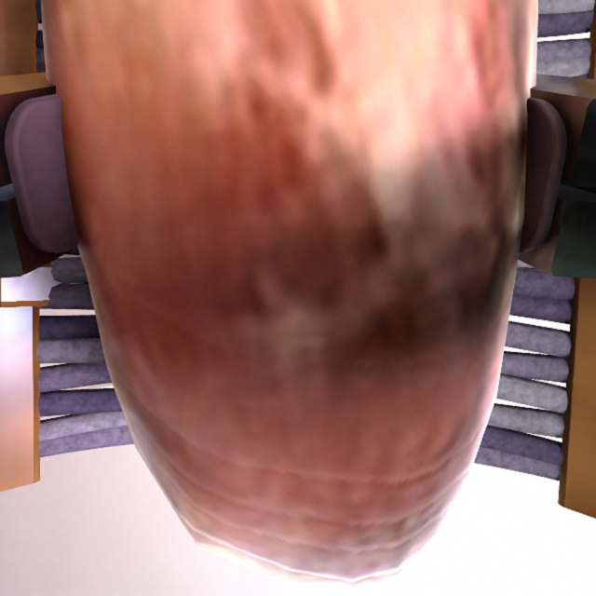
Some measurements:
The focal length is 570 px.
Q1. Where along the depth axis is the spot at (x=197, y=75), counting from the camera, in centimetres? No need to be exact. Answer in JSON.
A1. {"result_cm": 9}

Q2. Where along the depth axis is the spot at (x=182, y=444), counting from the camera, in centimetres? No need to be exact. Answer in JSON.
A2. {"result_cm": 11}

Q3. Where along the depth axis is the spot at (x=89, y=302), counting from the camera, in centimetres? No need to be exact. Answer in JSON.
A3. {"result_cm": 22}

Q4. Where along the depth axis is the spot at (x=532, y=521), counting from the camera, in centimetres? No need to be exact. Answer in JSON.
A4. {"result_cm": 49}

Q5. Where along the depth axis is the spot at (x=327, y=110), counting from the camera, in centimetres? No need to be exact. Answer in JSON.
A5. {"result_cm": 9}

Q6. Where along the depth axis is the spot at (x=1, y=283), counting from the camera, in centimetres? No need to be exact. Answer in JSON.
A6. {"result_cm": 20}

